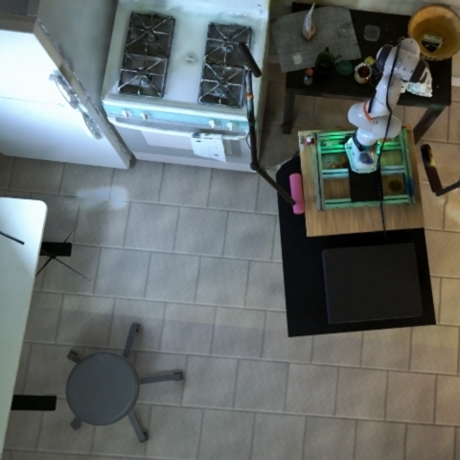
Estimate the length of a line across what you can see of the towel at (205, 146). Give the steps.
Actual size ≈ 18.6 cm
Edge pixels: (191, 145), (225, 148)
Apparent size = √((225 − 191)² + (148 − 145)²) = 34 px
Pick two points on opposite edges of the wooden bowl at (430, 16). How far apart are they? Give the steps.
Actual size ≈ 31.1 cm
Edge pixels: (421, 7), (452, 55)
Apparent size = √((452 − 421)² + (55 − 7)²) = 57 px
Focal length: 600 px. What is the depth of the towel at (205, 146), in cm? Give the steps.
Distance from the camera = focal length × actual size / apparent size = 600 × 18.6 / 34 = 328.2 cm
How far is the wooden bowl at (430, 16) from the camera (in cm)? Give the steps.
Distance from the camera = focal length × actual size / apparent size = 600 × 31.1 / 57 = 327.4 cm
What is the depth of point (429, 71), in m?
3.28
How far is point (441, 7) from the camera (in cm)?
319.9
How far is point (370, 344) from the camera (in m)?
3.71
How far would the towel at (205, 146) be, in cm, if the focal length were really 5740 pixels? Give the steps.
Distance from the camera = focal length × actual size / apparent size = 5740 × 18.6 / 34 = 3140.1 cm
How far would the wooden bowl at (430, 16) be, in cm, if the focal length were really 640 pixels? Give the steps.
Distance from the camera = focal length × actual size / apparent size = 640 × 31.1 / 57 = 349.2 cm
